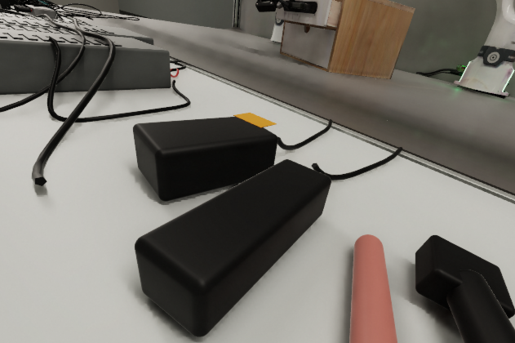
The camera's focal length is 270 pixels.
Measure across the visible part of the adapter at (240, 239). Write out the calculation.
Real size: about 4.2 cm
Edge pixels: (203, 203), (270, 267)
Size in pixels = sqrt((270 - 203)^2 + (267 - 203)^2) = 93 px
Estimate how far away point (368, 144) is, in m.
0.314
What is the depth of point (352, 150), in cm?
28.9
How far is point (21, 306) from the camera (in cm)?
9.7
